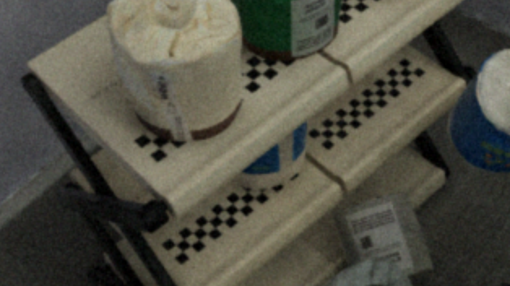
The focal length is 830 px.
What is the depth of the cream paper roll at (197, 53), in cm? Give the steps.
Actual span ≈ 11.5 cm
Opposite edges: (117, 69), (241, 45)
Span in pixels = √((241 − 117)² + (69 − 45)²) = 126 px
Depth = focal length × actual span ÷ span in pixels = 830 × 11.5 ÷ 126 = 75.8 cm
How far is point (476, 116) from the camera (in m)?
0.896
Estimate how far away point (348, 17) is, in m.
0.890
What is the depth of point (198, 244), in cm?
96.3
